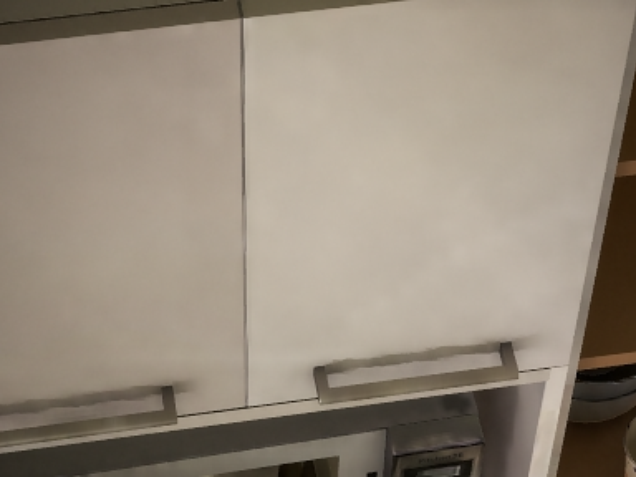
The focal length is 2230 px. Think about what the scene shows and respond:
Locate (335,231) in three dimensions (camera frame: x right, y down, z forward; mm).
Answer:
(14, -6, 1748)

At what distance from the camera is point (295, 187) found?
1697 millimetres

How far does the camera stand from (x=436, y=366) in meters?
1.93

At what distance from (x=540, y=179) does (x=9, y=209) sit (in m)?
0.41

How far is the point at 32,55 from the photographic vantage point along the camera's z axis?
1.53 m

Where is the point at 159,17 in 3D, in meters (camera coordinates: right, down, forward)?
(-0.109, -0.152, 1.536)

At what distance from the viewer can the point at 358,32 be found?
1569 mm

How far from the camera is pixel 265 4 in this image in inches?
60.87

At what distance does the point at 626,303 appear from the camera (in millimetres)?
2067

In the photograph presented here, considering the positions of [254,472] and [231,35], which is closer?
[231,35]

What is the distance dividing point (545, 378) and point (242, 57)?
0.54 meters

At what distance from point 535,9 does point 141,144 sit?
0.990 feet

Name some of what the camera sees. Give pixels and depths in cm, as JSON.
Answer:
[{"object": "bowl", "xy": [623, 401], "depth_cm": 231.8}]

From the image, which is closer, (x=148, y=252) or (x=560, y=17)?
(x=560, y=17)

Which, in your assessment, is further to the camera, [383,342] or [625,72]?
[383,342]

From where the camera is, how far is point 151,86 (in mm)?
1578

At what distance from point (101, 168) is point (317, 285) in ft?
0.80

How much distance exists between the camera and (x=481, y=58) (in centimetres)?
161.3
